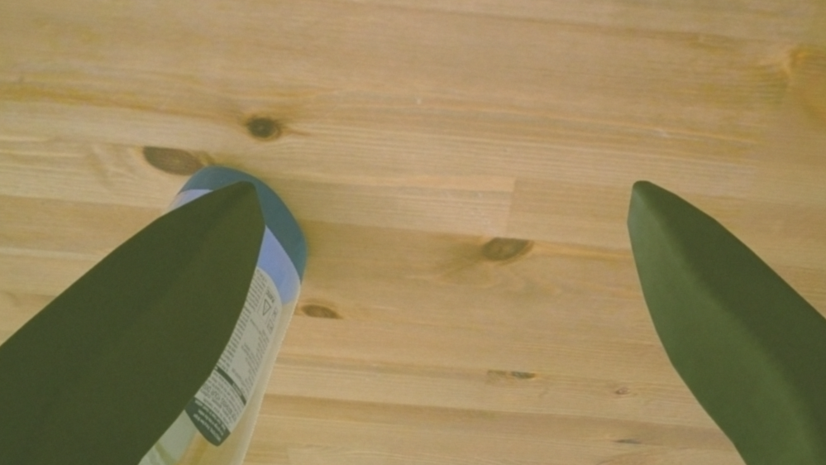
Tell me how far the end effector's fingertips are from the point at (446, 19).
It measures 6.1 in.
